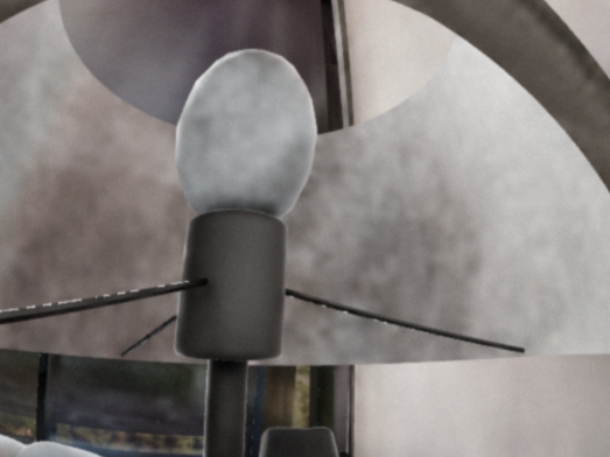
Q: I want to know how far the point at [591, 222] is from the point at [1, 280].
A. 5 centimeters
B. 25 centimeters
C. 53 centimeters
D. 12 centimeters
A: B
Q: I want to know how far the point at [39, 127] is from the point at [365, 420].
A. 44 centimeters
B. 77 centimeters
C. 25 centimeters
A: A
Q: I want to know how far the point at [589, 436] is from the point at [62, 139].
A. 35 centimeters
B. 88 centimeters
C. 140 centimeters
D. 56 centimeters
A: A
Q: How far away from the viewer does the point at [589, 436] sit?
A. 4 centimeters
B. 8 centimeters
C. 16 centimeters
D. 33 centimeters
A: C
